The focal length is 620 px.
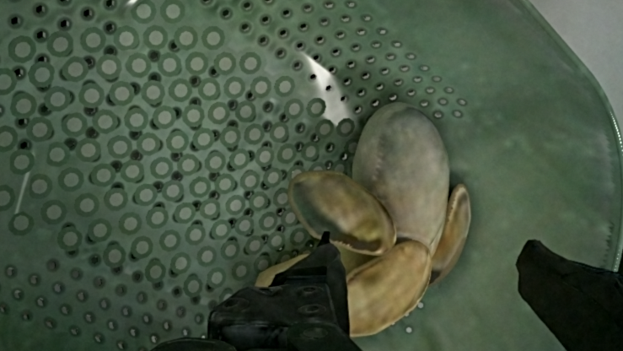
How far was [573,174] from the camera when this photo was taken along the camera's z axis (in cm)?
25.0

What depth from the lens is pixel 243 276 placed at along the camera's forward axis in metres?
0.271

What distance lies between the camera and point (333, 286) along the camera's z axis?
151 mm

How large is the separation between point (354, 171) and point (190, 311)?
0.089 metres

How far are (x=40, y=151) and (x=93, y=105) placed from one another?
24mm

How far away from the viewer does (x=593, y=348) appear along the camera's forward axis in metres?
0.135

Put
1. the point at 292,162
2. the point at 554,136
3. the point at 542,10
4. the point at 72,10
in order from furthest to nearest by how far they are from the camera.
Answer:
the point at 542,10
the point at 292,162
the point at 554,136
the point at 72,10

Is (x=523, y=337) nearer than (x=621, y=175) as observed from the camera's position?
No

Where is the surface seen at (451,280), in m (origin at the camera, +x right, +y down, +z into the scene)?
(0.067, 0.050, 0.299)

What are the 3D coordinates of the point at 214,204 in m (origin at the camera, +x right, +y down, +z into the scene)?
(-0.040, 0.012, 0.256)

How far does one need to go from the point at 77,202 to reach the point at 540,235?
191 mm

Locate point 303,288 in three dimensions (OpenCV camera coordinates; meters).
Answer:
(-0.002, 0.026, 0.144)

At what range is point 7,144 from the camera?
0.674ft

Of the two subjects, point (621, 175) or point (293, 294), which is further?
point (621, 175)

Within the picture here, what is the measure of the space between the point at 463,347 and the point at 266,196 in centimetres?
11.4

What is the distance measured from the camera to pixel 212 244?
0.260 metres

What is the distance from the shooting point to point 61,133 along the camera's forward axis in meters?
0.218

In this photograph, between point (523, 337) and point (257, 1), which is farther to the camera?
point (523, 337)

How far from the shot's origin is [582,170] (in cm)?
24.5

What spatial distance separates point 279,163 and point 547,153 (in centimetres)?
11.1

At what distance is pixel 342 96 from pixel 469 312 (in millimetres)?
117

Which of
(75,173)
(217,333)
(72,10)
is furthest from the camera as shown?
(75,173)

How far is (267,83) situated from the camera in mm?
251
